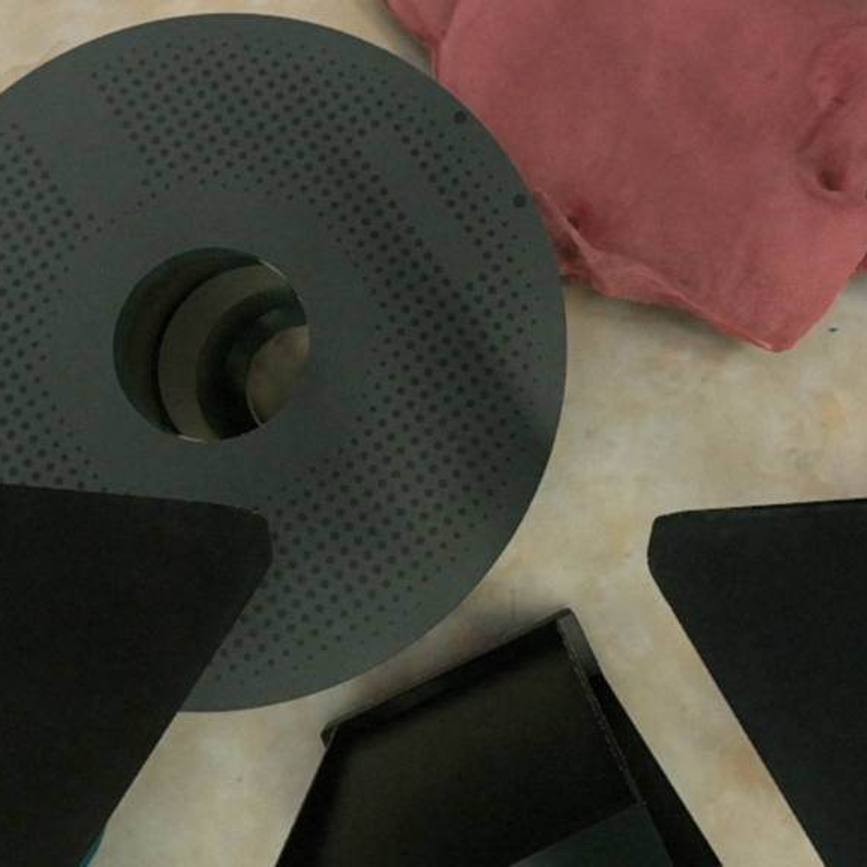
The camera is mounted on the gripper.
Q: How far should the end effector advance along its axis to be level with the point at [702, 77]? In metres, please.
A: Roughly 0.128 meters
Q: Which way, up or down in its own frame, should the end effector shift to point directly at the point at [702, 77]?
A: Up
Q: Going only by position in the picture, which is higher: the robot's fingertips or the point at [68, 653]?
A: The robot's fingertips
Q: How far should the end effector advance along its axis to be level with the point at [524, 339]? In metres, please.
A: Roughly 0.038 meters
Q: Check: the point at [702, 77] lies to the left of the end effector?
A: No
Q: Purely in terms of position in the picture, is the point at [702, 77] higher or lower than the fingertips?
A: Higher
